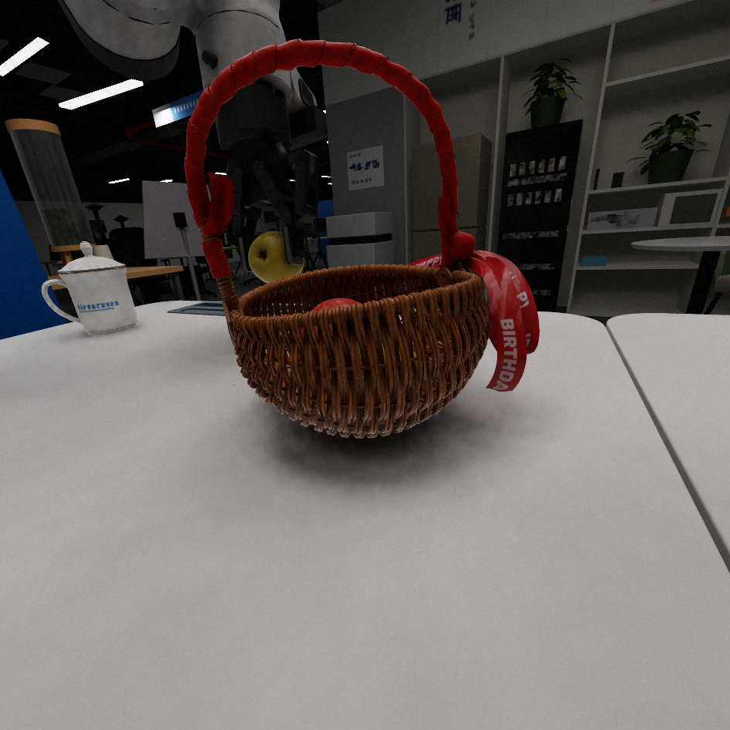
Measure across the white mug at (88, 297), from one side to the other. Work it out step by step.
Actual size ≈ 9.8 cm
Edges: (86, 272), (92, 334)
Size in pixels = √((92 − 86)² + (334 − 272)²) = 62 px
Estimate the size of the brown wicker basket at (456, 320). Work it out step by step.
Actual size ≈ 21.2 cm
Edges: (279, 44), (419, 423)
Size in pixels = √((419 − 279)² + (423 − 44)²) = 404 px
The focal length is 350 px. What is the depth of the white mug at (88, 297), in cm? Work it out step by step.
Depth = focal length × actual size / size in pixels = 350 × 9.8 / 62 = 55.3 cm
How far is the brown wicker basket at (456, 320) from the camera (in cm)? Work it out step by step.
Depth = focal length × actual size / size in pixels = 350 × 21.2 / 404 = 18.4 cm
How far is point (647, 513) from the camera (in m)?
0.15
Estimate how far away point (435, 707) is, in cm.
9.8
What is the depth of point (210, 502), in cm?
18.2
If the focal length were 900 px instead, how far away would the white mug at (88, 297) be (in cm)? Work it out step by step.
Depth = focal length × actual size / size in pixels = 900 × 9.8 / 62 = 142.3 cm
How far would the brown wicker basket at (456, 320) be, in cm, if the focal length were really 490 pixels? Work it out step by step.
Depth = focal length × actual size / size in pixels = 490 × 21.2 / 404 = 25.7 cm
